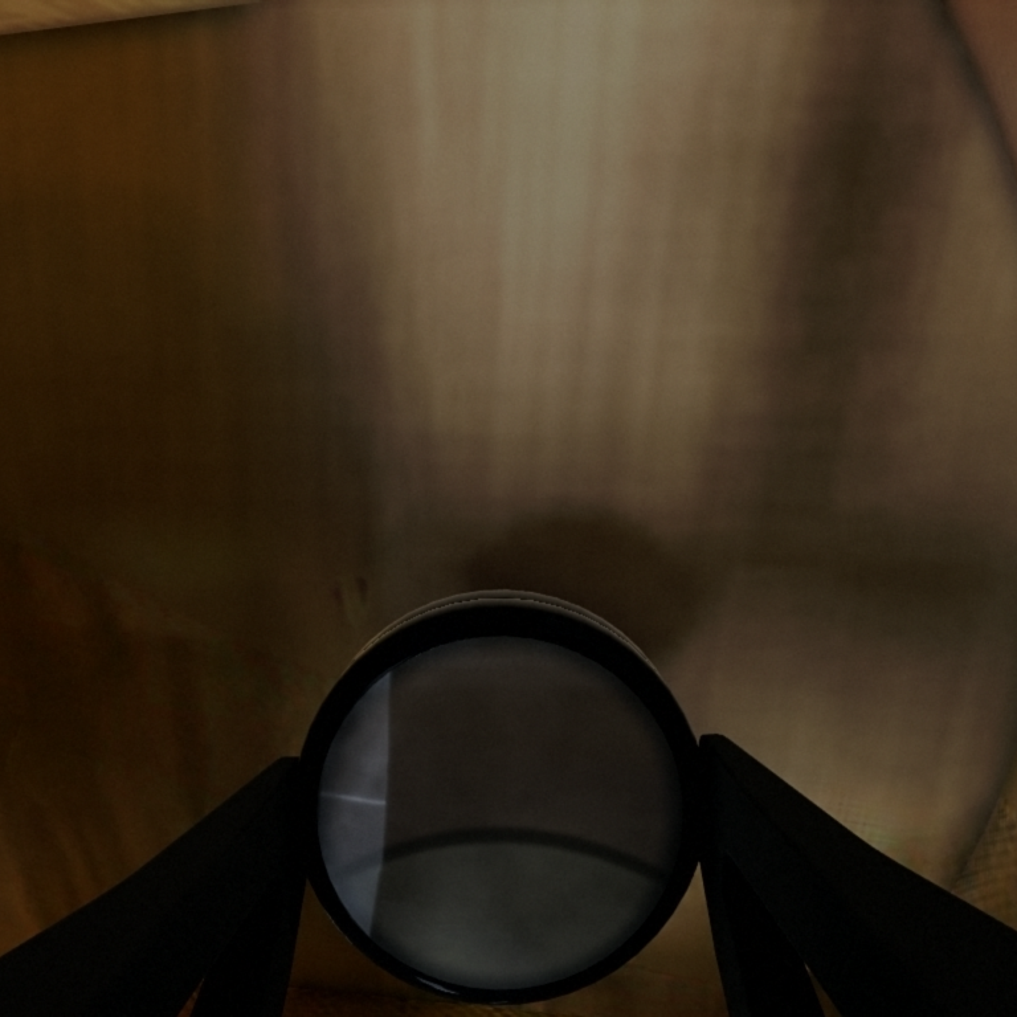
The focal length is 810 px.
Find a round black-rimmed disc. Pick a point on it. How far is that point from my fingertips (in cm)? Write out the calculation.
Where the fingertips would meet: pixel (500, 782), depth ≈ 10.8 cm
Round black-rimmed disc: pixel (511, 836), depth ≈ 10.0 cm
Forward = object depth − fingertip depth = 10.0 − 10.8 = -0.8 cm
Right of the fingertips ≈ 0.1 cm
Down from the fingertips ≈ 0.4 cm
Straight-line distance = √(forward² + right² + down²) = √((-0.8)² + 0.1² + 0.4²) = 0.9 cm
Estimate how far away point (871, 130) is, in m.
0.12
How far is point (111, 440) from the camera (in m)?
0.16
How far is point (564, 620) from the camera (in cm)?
10.0
